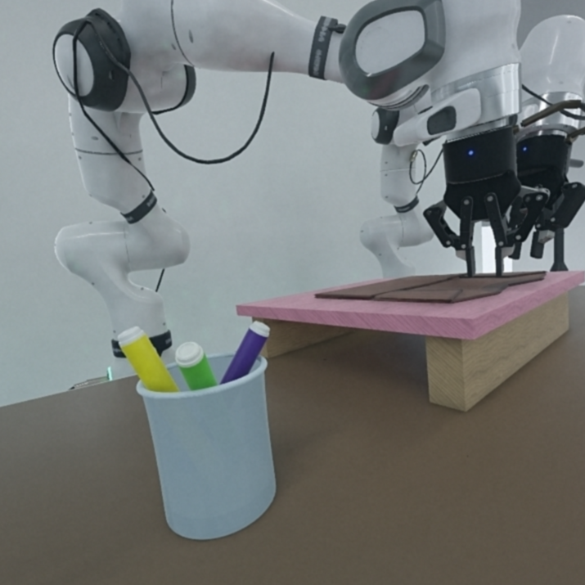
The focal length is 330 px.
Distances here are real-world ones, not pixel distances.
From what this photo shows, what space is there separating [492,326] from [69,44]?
60.9cm

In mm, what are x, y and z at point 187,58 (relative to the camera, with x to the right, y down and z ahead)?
(-141, -315, 461)

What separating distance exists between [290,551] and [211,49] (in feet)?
1.73

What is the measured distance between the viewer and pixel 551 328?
523 millimetres

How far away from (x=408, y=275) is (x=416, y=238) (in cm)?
12.2

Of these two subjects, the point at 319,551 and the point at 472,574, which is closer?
the point at 472,574

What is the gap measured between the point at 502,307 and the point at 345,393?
0.20 m

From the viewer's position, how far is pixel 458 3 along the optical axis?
0.32m

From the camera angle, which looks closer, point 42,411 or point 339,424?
point 339,424

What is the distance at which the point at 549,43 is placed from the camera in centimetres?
48.0

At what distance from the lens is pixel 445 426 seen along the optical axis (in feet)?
1.04

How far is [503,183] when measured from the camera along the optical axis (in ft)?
1.25

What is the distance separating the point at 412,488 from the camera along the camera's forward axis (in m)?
0.24

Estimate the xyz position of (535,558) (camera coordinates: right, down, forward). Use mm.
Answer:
(131, 144, 175)

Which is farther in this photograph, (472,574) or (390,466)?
(390,466)

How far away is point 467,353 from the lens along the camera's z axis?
34.1 cm

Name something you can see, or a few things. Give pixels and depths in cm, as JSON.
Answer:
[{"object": "raised platform", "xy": [510, 330], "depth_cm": 41.5}, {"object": "yellow pen", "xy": [145, 356], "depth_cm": 21.5}, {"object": "green pen", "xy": [198, 371], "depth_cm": 19.8}, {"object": "purple pen", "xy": [256, 339], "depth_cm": 25.3}]

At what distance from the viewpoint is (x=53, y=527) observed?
245 mm
